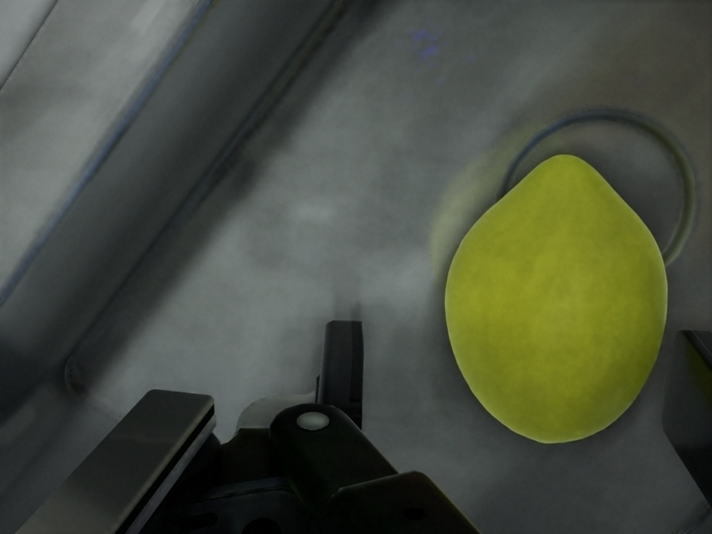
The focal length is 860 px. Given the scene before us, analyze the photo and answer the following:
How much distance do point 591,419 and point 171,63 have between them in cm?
9.7

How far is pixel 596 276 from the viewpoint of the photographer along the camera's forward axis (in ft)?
0.474

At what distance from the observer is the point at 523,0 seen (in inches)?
6.46

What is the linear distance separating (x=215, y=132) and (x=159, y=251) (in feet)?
0.126

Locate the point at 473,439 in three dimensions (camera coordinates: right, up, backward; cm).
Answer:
(2.7, -4.0, -19.6)

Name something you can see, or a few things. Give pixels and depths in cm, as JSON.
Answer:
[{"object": "yellow lemon", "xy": [530, 356], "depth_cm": 14.8}]

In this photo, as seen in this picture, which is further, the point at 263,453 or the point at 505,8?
the point at 505,8

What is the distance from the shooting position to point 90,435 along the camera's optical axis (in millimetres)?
186

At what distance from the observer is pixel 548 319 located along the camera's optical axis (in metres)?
0.146

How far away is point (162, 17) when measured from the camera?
9.8 cm

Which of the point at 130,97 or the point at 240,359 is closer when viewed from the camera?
the point at 130,97

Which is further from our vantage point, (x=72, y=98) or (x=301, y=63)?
(x=301, y=63)

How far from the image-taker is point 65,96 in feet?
0.332

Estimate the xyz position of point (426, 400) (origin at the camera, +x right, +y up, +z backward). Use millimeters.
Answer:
(16, -30, -193)

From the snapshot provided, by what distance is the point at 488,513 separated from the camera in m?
0.203

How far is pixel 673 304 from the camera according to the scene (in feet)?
0.607

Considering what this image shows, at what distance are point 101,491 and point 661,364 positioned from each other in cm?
13.4
